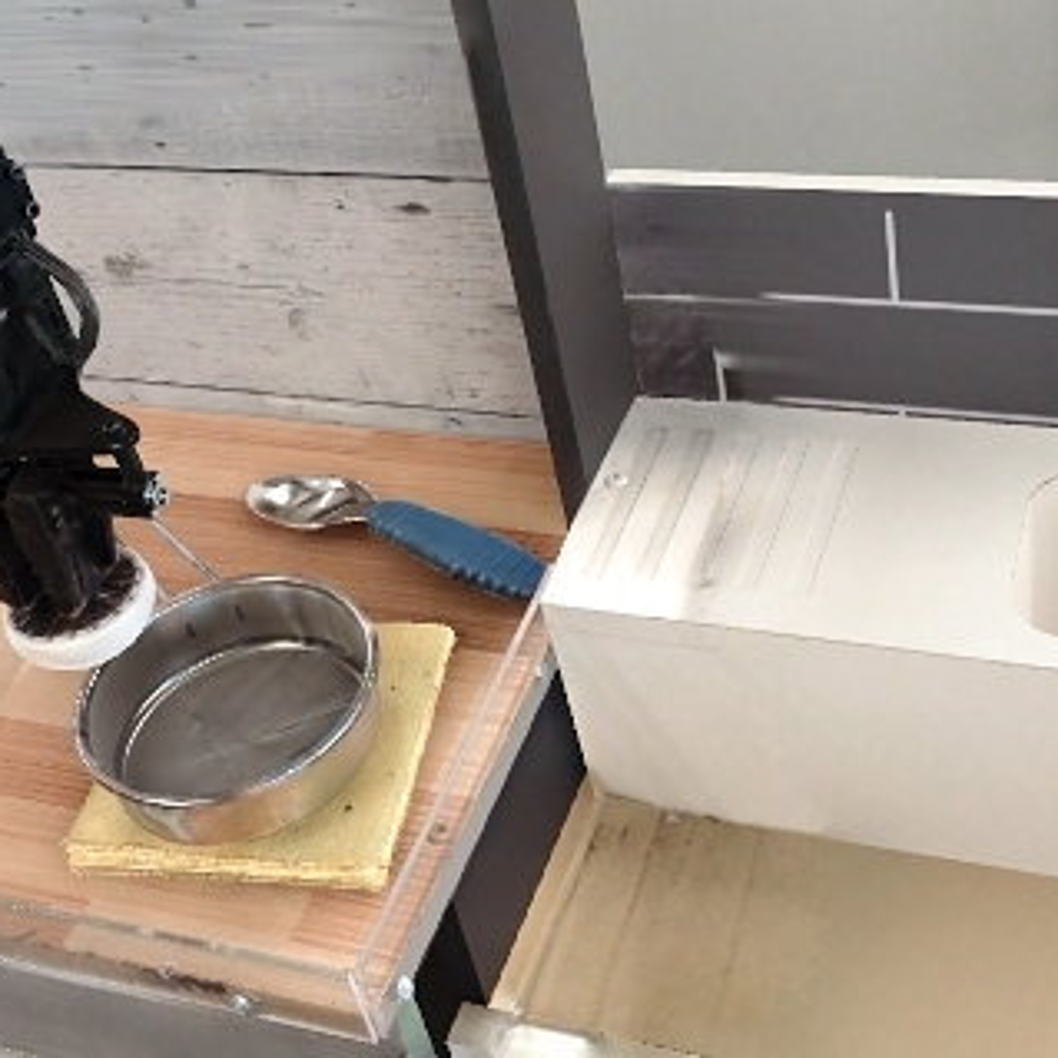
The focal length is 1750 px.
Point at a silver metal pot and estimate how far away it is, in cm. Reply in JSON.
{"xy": [237, 661], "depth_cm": 59.4}
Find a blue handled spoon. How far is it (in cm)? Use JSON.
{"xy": [429, 535], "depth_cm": 61.6}
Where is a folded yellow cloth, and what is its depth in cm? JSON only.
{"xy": [121, 847], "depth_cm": 53.3}
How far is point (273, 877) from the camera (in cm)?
52.5
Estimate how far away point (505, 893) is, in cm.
57.7
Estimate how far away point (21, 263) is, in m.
0.48
